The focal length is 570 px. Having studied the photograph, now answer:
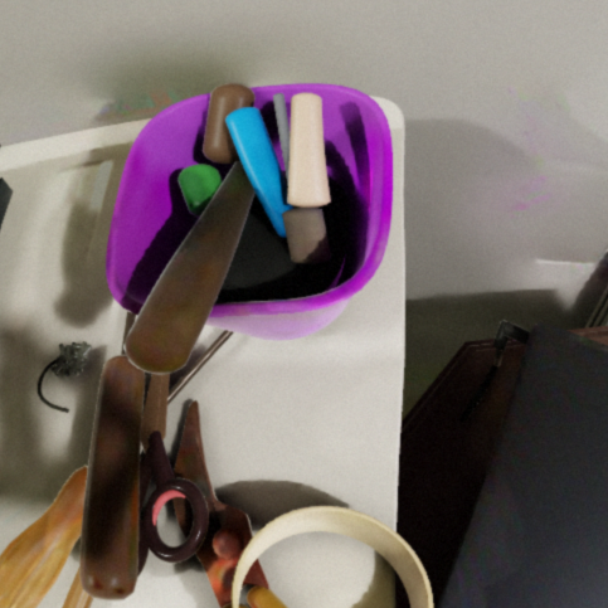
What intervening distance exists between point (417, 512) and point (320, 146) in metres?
0.240

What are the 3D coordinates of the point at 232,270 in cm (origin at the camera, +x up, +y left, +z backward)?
(1.6, 3.4, -27.2)

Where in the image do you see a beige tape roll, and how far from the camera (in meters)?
(405, 568), 0.229 meters

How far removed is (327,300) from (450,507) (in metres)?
0.211

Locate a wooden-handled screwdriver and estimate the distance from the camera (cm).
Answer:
(20, 578), 24.0 cm

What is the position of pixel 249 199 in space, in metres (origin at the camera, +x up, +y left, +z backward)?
(0.048, 0.025, -0.263)

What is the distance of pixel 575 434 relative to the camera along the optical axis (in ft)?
0.949

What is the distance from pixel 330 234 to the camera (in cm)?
27.7

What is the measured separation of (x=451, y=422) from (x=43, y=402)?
0.871 feet

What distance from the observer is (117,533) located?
22.5 centimetres

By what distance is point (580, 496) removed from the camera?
0.904ft

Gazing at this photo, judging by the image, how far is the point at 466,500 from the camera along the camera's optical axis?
35.3 cm

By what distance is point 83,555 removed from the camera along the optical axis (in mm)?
221

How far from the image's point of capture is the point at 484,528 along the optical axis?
28.0 cm

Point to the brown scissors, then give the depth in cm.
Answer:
(171, 485), 25.6 cm

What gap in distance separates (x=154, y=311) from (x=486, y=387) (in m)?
0.262

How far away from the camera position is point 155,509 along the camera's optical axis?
0.829 ft
